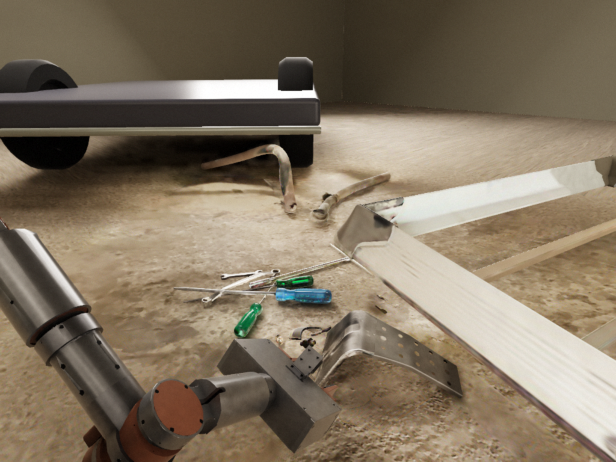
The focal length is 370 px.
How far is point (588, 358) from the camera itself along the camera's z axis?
1.325ft

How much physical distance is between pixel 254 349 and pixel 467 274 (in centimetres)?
31.1

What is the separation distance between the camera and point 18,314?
32.6 centimetres

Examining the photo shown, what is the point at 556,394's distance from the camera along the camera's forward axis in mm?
421

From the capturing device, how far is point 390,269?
0.640 metres

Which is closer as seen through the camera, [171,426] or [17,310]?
[171,426]

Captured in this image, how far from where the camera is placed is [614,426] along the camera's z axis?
37.9 centimetres

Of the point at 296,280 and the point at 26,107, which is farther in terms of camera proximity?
the point at 26,107

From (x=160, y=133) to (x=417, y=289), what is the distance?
1048mm

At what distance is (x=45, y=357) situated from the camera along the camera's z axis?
32.4 cm

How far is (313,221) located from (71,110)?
36.43 inches

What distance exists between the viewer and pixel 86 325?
0.340 m

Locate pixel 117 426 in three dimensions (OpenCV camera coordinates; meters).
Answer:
(-0.159, 0.164, 0.312)

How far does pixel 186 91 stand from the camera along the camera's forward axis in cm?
166.2

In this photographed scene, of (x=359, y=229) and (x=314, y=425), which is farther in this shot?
(x=359, y=229)

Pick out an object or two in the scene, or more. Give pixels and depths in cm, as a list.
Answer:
- perforated metal bracket (369, 343): 61.8 cm
- silver ring spanner (277, 272): 98.7 cm
- green handled screwdriver (239, 328): 74.3 cm
- blue handled screwdriver (309, 296): 84.5 cm
- curved pipe (261, 150): 146.5 cm
- beige-grey rod (328, 198): 143.2 cm

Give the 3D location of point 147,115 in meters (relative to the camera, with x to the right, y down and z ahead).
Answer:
(-0.561, -0.403, 1.307)

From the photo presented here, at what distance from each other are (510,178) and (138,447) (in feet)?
3.205
